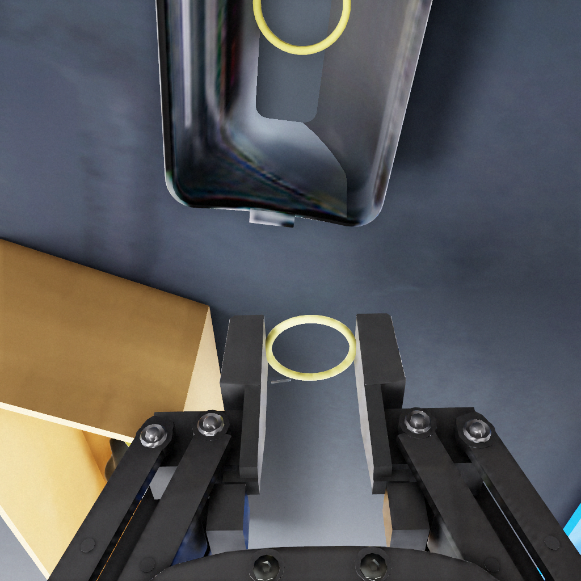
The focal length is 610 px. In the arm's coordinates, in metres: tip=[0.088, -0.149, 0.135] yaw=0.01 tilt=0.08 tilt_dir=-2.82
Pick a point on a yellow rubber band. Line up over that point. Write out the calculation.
Yellow rubber band: at (266, 30)
Spot straight below the gripper: (318, 223)
Offset right in the image ≈ -0.012 m
Offset up in the image ≈ 0.053 m
Image right, in the arm's axes = (cos(yaw), sin(yaw)) = (cos(0.01), sin(0.01)) = (1.000, 0.010)
Image up, in the arm's axes = (-sin(yaw), cos(yaw)) = (-0.010, 1.000)
Move = offset right × image right + offset up × image up = -0.012 × (1.000, 0.010) + 0.053 × (-0.010, 1.000) = (-0.013, 0.053) m
Target = tip + move = (0.088, -0.149) + (-0.013, 0.053) = (0.075, -0.096) m
Distance to move = √((-0.013)² + 0.053²) = 0.055 m
Lined up before the move (within 0.02 m)? 0.055 ≥ 0.02, so no
